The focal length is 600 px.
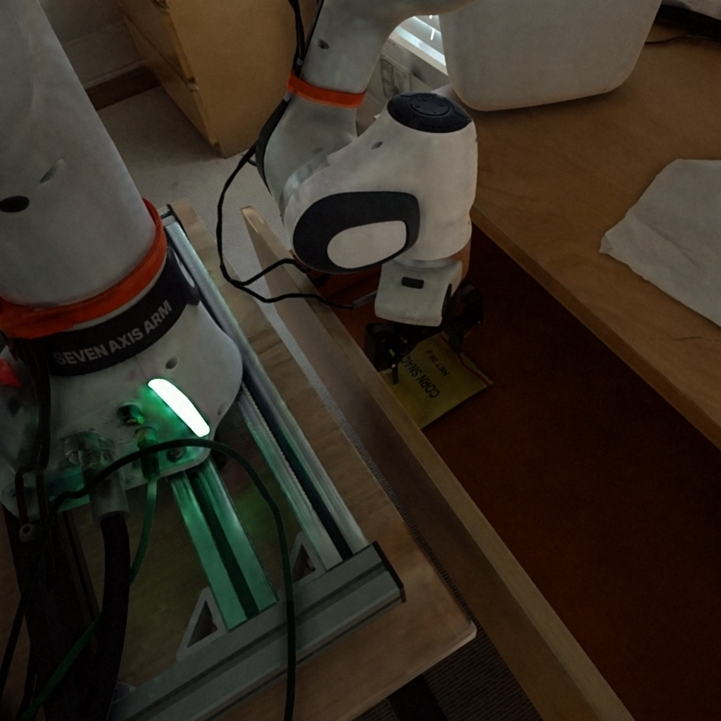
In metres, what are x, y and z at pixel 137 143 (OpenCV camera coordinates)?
(-0.803, -0.781, 2.180)

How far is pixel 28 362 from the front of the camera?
39.4 cm

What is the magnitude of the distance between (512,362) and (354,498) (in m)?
0.365

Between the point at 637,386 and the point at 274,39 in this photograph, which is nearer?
the point at 637,386

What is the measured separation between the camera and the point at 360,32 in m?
0.491

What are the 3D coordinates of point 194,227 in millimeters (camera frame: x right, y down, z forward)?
(-202, -162, 735)

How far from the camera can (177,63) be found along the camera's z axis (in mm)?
1837

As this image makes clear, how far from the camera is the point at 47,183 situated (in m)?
0.305

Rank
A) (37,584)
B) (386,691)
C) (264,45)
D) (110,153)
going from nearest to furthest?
(110,153), (386,691), (37,584), (264,45)

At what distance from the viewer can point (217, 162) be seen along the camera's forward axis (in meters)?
2.050

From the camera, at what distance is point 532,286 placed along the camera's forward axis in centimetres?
85.4

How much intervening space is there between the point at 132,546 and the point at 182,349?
17.7 cm

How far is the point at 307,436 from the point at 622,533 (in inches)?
14.08

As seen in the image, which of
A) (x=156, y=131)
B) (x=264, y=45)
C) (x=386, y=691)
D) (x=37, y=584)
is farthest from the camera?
(x=156, y=131)

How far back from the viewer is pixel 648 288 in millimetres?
550

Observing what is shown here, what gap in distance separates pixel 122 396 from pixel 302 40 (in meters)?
0.328

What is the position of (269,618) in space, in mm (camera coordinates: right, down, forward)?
(-62, 177, 414)

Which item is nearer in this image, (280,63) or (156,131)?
(280,63)

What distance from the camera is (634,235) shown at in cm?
58.7

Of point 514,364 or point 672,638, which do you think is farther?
point 514,364

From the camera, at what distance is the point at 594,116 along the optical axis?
71.0 centimetres

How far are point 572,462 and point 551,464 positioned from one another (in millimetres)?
24

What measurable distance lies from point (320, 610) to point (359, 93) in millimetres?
433
